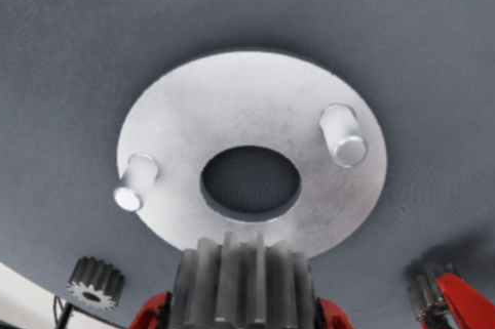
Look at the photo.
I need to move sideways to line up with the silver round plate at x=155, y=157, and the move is 0.04 meters to the left.
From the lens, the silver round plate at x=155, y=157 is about 0.14 meters away.
